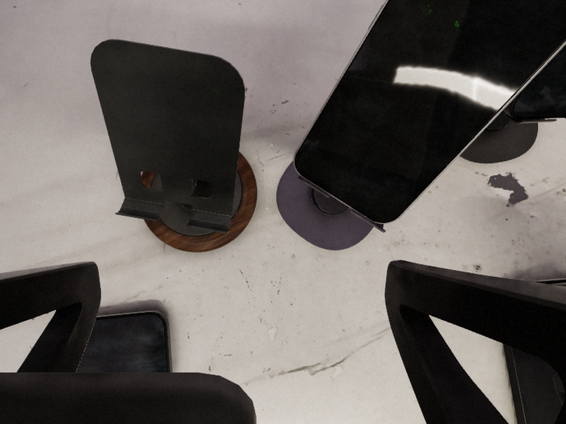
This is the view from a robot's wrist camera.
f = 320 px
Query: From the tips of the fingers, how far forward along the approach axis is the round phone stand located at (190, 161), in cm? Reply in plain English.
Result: The approach depth from the fingertips to the round phone stand located at (190, 161) is about 7.8 centimeters.
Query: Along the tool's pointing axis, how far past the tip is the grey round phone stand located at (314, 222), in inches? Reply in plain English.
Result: In the gripper's forward direction, the gap from the tips to the grey round phone stand located at (314, 222) measures 5.7 inches.
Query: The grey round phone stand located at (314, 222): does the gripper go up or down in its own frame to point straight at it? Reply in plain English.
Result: In the gripper's own frame, the vertical direction toward the grey round phone stand located at (314, 222) is down.
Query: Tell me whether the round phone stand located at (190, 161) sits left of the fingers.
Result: yes
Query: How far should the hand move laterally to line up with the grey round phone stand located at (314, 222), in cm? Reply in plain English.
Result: Relative to the jaws, the side-to-side position of the grey round phone stand located at (314, 222) is 5.6 centimeters to the right.
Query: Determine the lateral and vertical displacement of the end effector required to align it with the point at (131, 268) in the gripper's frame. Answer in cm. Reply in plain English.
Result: In the gripper frame, pointing the fingers straight at the point at (131, 268) calls for a shift of 8.8 centimeters to the left and 6.9 centimeters down.
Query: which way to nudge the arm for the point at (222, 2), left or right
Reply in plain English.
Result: The point at (222, 2) is positioned to the gripper's left.
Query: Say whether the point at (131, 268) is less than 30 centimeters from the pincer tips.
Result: yes
